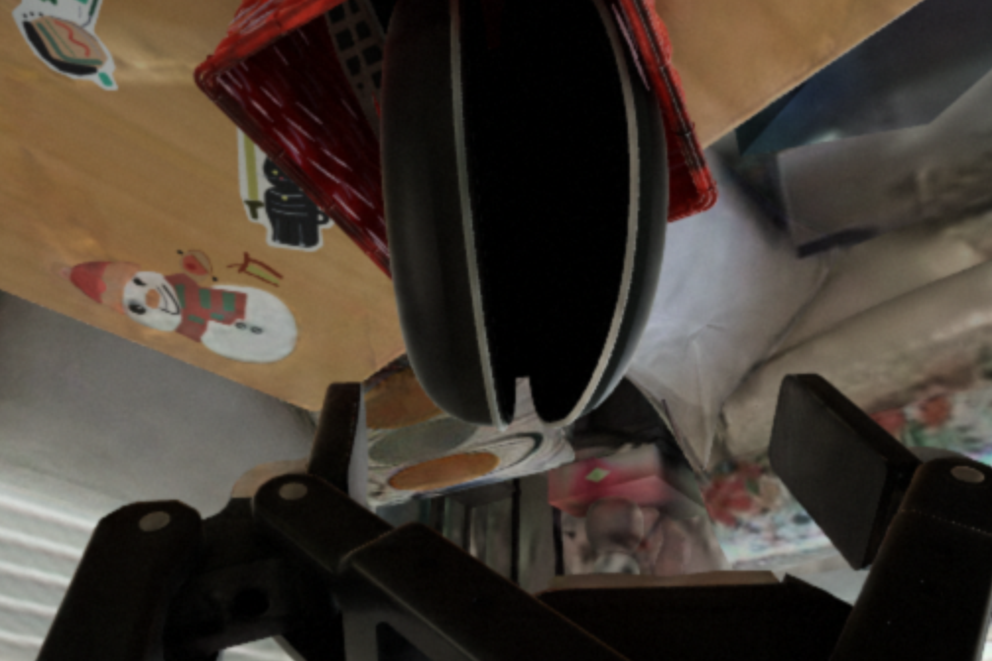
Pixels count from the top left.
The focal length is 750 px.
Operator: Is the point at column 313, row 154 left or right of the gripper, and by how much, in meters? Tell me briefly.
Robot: Maybe 0.069 m left.
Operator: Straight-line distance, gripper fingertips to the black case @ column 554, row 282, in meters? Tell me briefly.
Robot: Distance is 0.101 m.
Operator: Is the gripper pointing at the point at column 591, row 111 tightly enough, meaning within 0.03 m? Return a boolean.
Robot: false
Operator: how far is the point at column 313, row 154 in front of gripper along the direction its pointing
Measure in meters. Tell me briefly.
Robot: Looks like 0.136 m.
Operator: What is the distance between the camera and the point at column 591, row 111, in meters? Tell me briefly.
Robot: About 0.276 m from the camera.
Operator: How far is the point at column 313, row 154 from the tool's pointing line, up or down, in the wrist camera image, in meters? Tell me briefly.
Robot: You need 0.032 m up.
